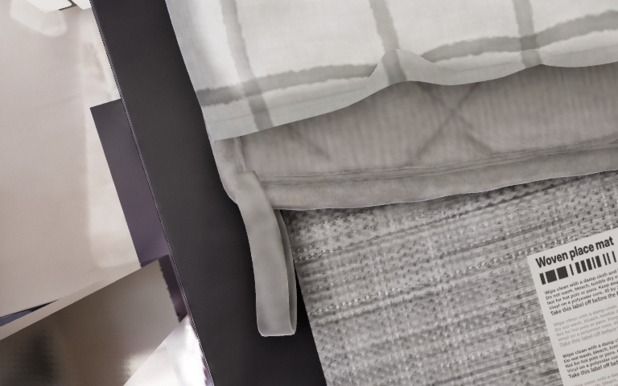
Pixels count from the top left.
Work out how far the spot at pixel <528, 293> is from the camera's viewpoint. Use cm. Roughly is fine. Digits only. 16
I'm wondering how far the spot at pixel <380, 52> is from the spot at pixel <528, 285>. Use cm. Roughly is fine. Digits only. 10
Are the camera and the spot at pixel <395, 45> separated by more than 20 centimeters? No
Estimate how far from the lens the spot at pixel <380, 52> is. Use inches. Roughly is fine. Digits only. 5
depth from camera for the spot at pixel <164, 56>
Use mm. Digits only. 161
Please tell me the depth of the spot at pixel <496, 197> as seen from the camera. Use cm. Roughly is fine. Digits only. 16
